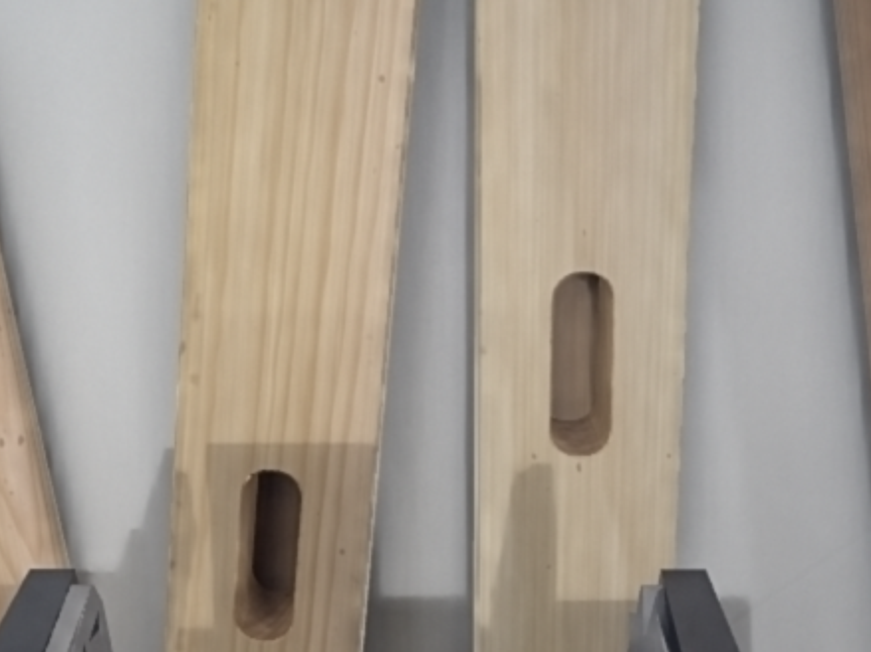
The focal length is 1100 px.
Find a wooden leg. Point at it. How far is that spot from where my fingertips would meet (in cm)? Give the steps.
Where the fingertips would meet: at (369, 635), depth: about 11.0 cm
Wooden leg: at (274, 466), depth: about 18.3 cm
Forward = object depth - fingertip depth = 18.3 - 11.0 = 7.3 cm
Right of the fingertips: about -2.0 cm
Down from the fingertips: about -1.7 cm
Straight-line distance = sqrt(forward^2 + right^2 + down^2) = sqrt(7.3^2 + (-2.0)^2 + (-1.7)^2) = 7.8 cm
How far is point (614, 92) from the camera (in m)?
0.170
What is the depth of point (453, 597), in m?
0.211
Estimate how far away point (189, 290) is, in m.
0.177
